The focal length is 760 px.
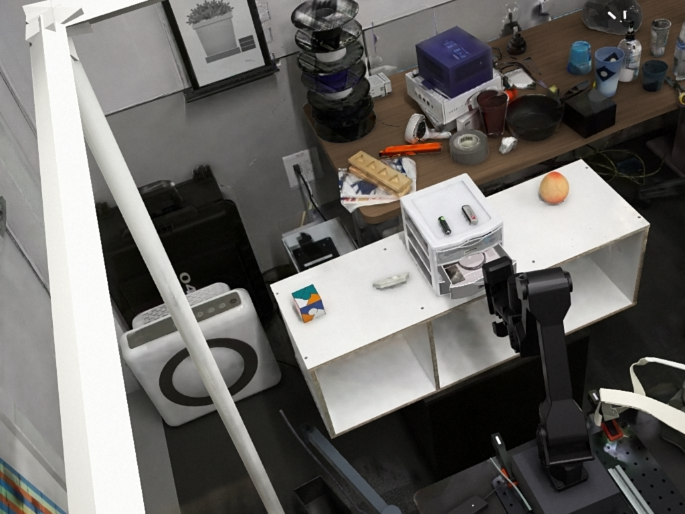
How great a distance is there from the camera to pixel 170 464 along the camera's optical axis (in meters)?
2.56

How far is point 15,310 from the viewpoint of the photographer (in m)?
2.00

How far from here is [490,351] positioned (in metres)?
2.07

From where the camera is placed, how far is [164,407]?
2537 mm

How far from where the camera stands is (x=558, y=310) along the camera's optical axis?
4.154 ft

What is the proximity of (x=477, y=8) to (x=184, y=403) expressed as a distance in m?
1.67

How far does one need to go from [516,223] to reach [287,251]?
93.3 centimetres

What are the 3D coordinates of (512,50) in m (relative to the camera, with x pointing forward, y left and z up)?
(2.599, -0.577, 0.702)

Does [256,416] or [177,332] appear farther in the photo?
[256,416]

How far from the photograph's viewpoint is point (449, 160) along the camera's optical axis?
2.29 meters

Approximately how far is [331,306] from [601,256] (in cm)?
82.1

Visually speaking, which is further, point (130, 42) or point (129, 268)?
point (129, 268)

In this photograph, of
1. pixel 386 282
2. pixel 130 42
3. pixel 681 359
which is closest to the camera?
pixel 386 282

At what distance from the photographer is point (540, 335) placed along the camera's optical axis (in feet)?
4.23

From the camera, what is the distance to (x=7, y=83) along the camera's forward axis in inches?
88.46

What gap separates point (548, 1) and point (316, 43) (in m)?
0.97

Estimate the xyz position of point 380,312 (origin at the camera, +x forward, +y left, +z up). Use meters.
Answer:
(1.836, -0.092, -0.133)

